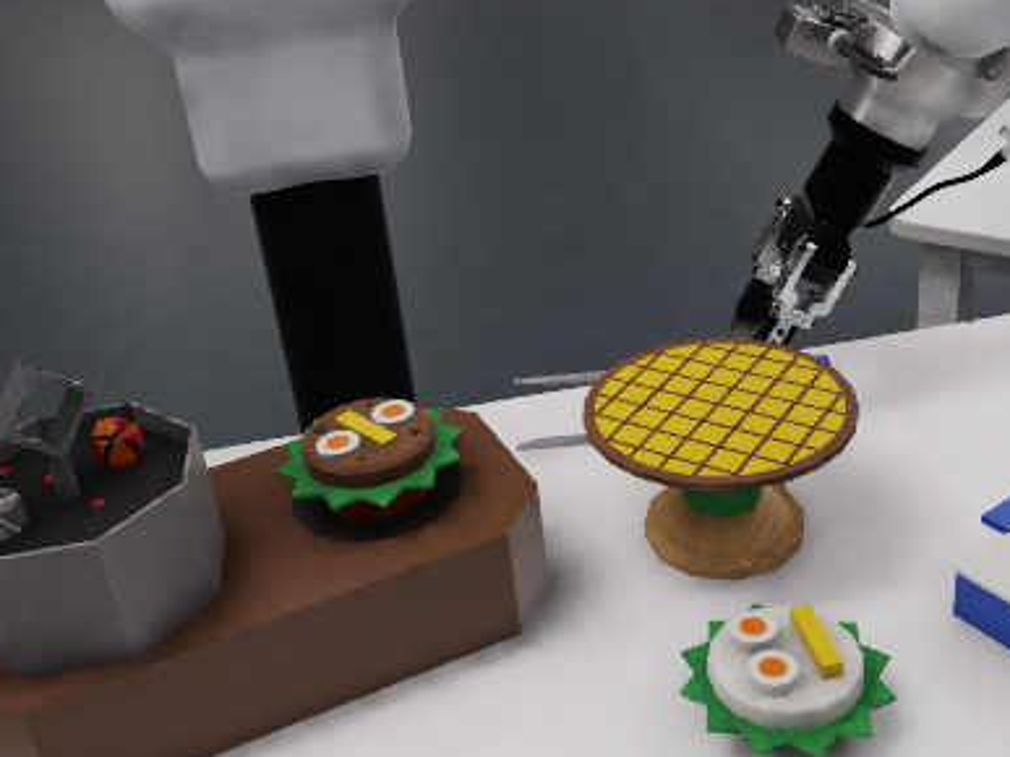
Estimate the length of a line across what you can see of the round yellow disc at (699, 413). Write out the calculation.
Actual size ~ 15.9 cm
Opposite edges: (582, 413), (858, 413)
Size in the image = 858 - 582 = 276 px
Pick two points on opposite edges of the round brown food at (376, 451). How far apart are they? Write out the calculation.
Actual size ~ 9.3 cm
Opposite edges: (289, 461), (451, 444)
Size in the image = sqrt((451 - 289)**2 + (461 - 444)**2) = 163 px
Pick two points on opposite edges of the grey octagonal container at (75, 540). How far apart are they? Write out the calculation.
Actual size ~ 15.9 cm
Opposite edges: (21, 678), (131, 402)
Size in the image = sqrt((131 - 21)**2 + (678 - 402)**2) = 297 px
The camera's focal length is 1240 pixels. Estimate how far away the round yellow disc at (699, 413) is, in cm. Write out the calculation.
Depth = focal length * actual size / size in the image = 1240 * 15.9 / 276 = 71.4 cm
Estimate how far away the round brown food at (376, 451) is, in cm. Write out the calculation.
Depth = focal length * actual size / size in the image = 1240 * 9.3 / 163 = 70.7 cm
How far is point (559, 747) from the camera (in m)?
0.634
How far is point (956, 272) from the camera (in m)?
1.176
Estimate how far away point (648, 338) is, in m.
2.485
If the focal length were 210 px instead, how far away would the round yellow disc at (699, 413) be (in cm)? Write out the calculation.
Depth = focal length * actual size / size in the image = 210 * 15.9 / 276 = 12.1 cm
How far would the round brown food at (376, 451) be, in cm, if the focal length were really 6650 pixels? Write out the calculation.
Depth = focal length * actual size / size in the image = 6650 * 9.3 / 163 = 379.4 cm
